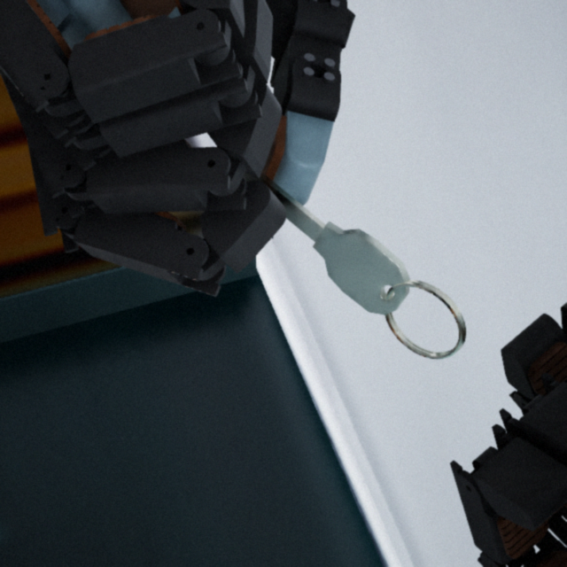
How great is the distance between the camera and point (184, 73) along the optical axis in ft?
1.899

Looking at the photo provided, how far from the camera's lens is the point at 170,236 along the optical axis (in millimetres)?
637

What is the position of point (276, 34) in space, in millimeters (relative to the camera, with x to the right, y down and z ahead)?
(-2, -87, 700)

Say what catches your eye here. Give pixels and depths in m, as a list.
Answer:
- silver key (341, 255): 0.649 m

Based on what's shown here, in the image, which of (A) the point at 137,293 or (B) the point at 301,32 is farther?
(A) the point at 137,293

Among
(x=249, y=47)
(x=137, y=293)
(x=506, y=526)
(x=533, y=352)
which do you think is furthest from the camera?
(x=137, y=293)

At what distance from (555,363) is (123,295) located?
1315 mm

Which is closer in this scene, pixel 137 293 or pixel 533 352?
pixel 533 352

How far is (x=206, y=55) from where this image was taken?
57.7cm

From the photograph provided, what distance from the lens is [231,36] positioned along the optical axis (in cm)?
59.0

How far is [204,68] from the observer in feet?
1.933

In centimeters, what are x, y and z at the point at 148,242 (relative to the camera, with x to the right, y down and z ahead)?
(-4.3, -1.3, 63.8)

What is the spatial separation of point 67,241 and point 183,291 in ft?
4.378

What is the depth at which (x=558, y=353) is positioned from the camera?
67.8cm

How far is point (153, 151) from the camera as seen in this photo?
0.618 metres

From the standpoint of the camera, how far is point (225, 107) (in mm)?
611

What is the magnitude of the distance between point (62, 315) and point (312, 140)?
1335 mm

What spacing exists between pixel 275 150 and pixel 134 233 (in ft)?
0.173
